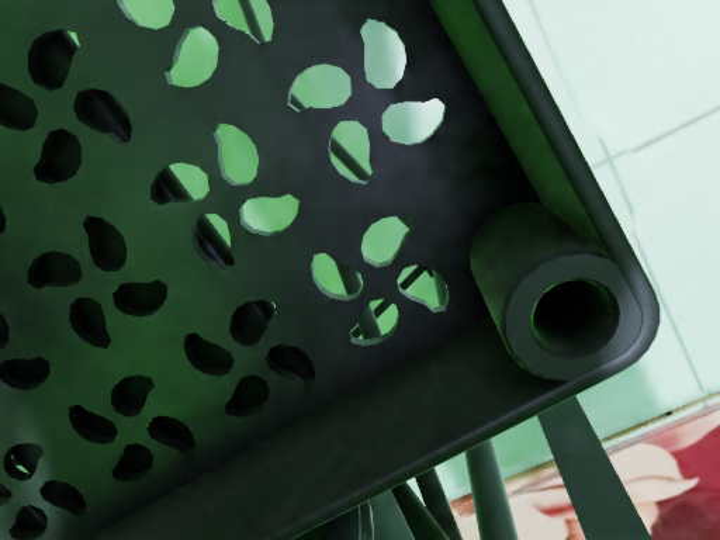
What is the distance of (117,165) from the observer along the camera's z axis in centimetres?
8.5

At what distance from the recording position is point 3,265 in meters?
0.090

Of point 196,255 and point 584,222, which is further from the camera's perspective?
point 196,255

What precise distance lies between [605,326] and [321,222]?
1.62 inches

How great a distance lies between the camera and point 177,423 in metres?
0.102

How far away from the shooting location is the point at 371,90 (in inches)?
3.16

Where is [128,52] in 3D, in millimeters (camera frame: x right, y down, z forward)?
(-31, -29, 80)

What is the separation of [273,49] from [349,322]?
0.041 meters

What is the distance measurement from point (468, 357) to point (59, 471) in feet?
0.241

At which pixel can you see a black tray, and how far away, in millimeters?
(535, 236), 70 millimeters

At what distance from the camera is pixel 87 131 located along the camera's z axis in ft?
0.273

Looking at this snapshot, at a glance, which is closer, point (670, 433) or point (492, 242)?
point (492, 242)

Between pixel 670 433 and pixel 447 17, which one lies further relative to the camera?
pixel 670 433

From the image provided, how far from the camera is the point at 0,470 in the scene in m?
0.102

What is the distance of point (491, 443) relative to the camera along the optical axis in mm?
297

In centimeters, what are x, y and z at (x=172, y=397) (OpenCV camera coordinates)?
(-3.1, 2.1, 9.7)

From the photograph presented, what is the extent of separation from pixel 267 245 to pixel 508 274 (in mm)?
37

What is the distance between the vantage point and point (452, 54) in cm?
7.8
